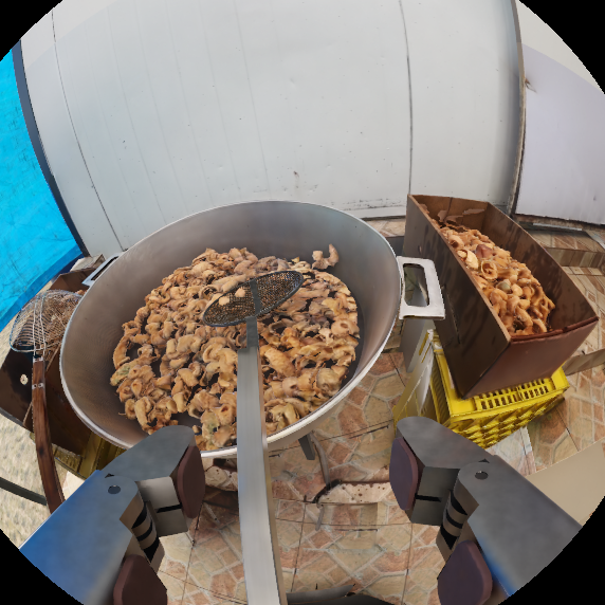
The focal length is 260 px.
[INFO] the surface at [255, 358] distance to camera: 252 mm
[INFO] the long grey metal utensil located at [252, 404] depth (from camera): 207 mm
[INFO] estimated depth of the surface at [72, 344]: 322 mm
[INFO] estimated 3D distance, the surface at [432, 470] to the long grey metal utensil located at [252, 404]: 164 mm
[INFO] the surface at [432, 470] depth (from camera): 73 mm
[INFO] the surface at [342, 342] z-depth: 396 mm
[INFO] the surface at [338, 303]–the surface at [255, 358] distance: 238 mm
